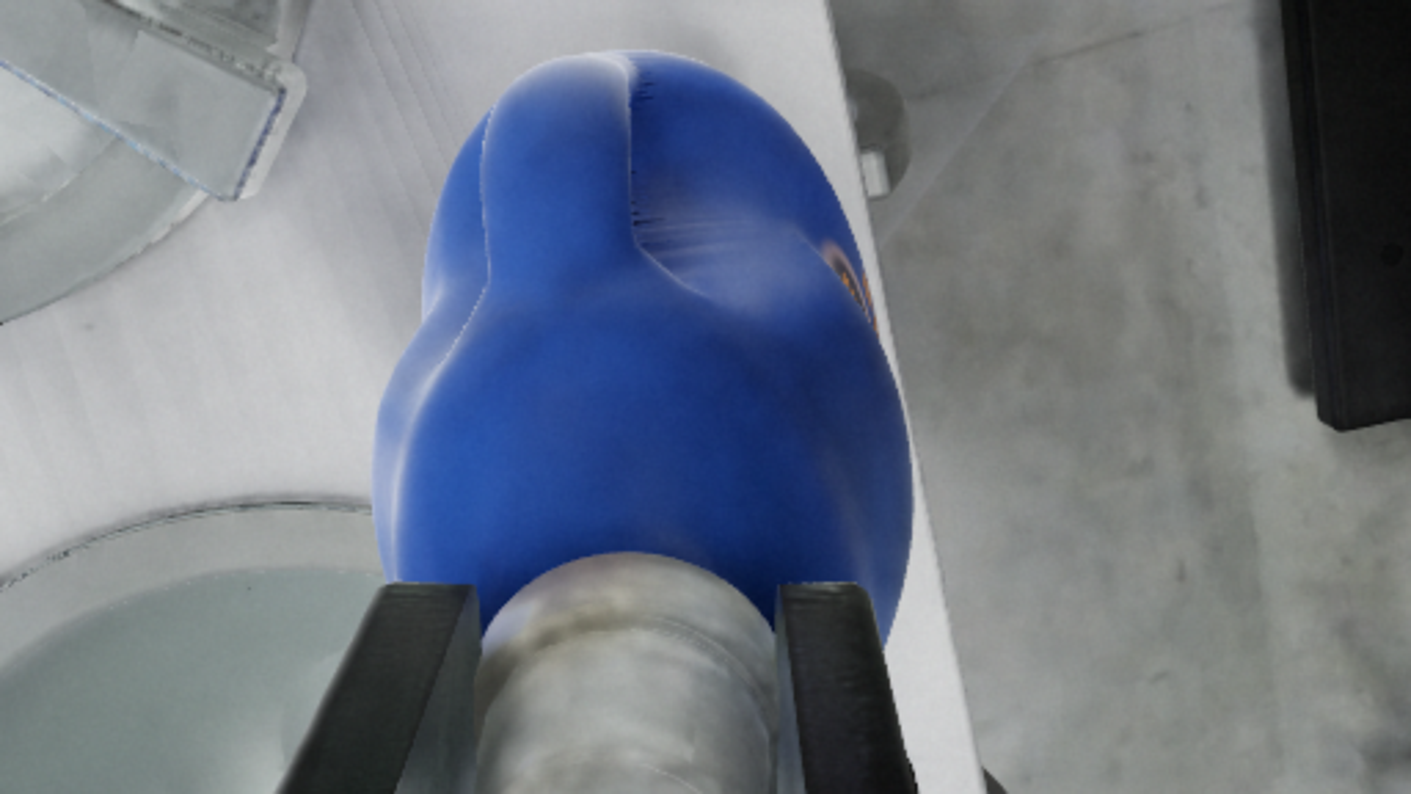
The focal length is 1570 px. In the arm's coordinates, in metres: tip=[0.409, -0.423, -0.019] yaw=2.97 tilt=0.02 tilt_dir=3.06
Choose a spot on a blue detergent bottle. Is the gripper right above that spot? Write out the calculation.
Blue detergent bottle: at (657, 296)
Going straight down, the gripper lands at: (628, 665)
Error right in the image ≈ 0.003 m
Error up in the image ≈ 0.026 m
Image right, in the arm's axes = (cos(yaw), sin(yaw)) = (cos(2.97), sin(2.97)) = (-0.985, 0.171)
Image up, in the arm's axes = (-sin(yaw), cos(yaw)) = (-0.171, -0.985)
Move = error right · image right + error up · image up = 0.003 · (-0.985, 0.171) + 0.026 · (-0.171, -0.985) = (-0.007, -0.025) m
New position = tip + move = (0.409, -0.423) + (-0.007, -0.025) = (0.402, -0.448) m
Distance to move = √((-0.007)² + (-0.025)²) = 0.026 m
Lined up (within 0.02 m)? 0.026 ≥ 0.02, so no
